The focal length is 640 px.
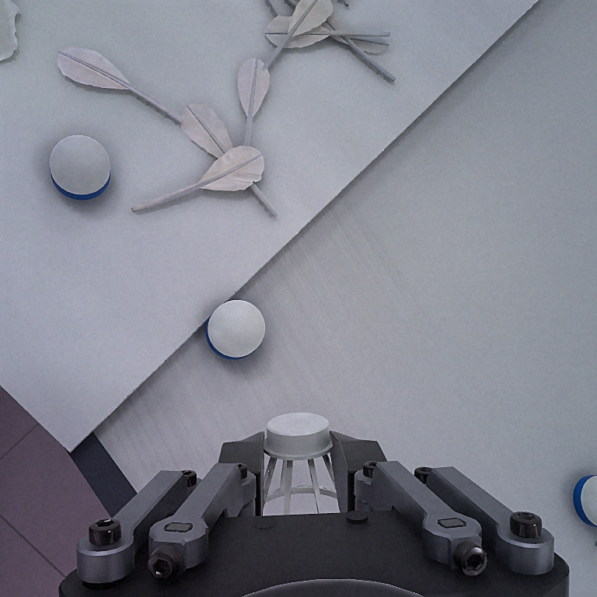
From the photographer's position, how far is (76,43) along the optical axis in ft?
1.056

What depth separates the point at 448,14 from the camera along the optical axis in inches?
15.75

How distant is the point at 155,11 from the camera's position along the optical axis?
0.340 meters

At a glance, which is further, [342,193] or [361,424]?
[342,193]

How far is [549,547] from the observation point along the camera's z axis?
0.115 metres

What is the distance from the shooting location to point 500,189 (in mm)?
381

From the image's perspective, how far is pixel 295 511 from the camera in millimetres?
296

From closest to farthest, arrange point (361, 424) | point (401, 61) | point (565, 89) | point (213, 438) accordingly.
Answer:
point (213, 438) < point (361, 424) < point (401, 61) < point (565, 89)

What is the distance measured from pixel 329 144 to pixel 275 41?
6.6 cm

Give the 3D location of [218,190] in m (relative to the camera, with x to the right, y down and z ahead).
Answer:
(-0.040, -0.054, 0.323)

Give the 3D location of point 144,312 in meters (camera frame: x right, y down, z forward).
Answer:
(-0.071, 0.006, 0.295)

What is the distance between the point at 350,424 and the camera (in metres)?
0.315

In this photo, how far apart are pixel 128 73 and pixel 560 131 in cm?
26.5

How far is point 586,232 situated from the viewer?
0.391 metres

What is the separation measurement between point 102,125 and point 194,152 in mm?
46

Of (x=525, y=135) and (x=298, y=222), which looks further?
(x=525, y=135)

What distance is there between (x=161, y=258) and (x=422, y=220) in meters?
0.147
